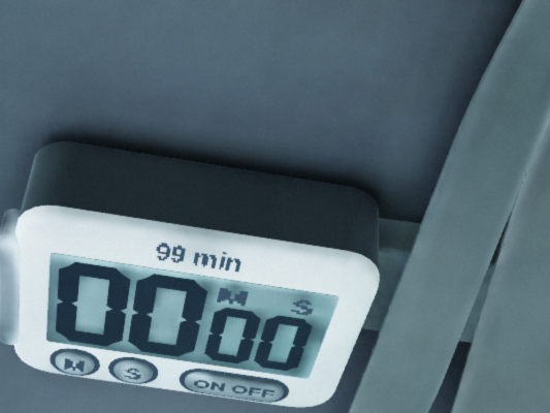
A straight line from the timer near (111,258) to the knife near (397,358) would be eight centimetres long.
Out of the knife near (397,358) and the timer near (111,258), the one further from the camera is the knife.
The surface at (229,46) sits twenty-three centimetres from the camera.
